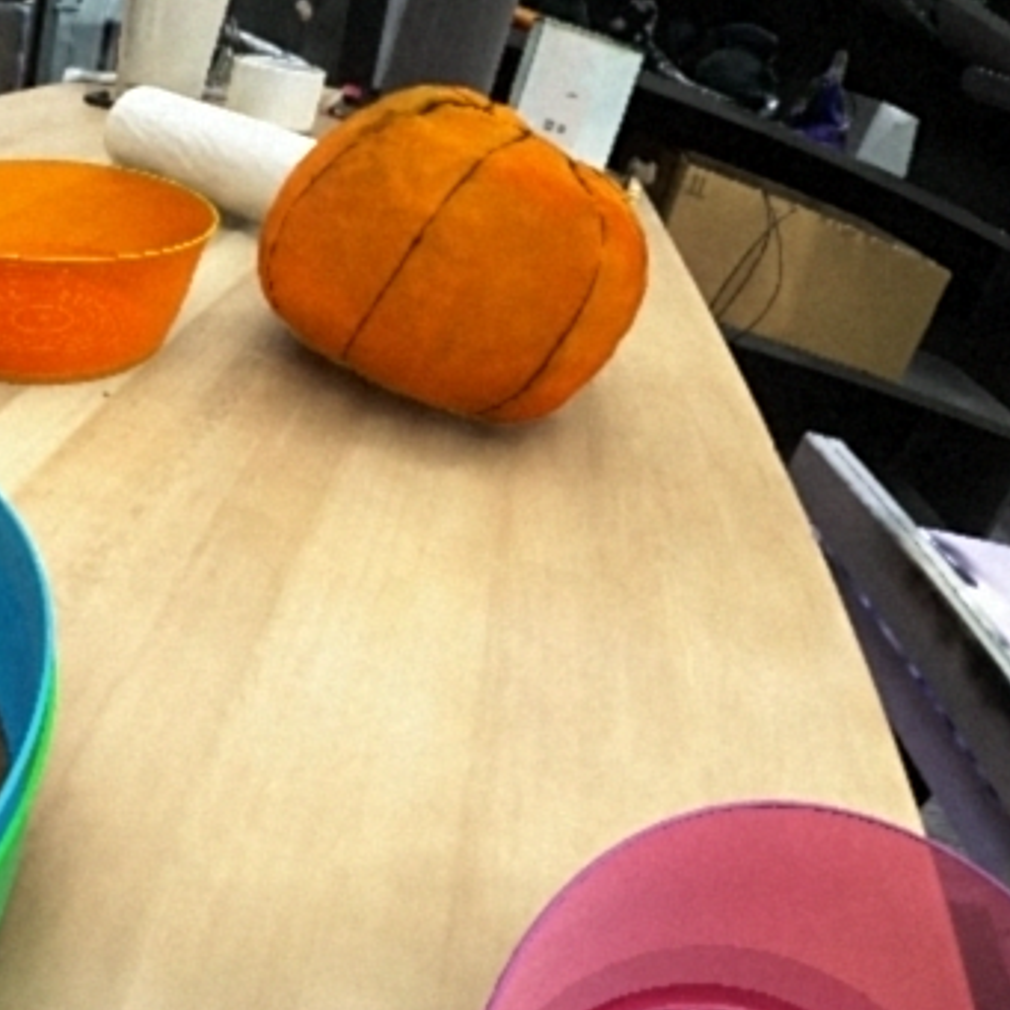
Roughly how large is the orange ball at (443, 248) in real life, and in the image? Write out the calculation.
True size ≈ 12.9 cm
Edge pixels: (299, 158), (614, 355)
Size in pixels = √((614 - 299)² + (355 - 158)²) = 372 px
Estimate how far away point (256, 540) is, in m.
0.224
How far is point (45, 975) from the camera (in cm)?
11.6
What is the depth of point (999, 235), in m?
1.405
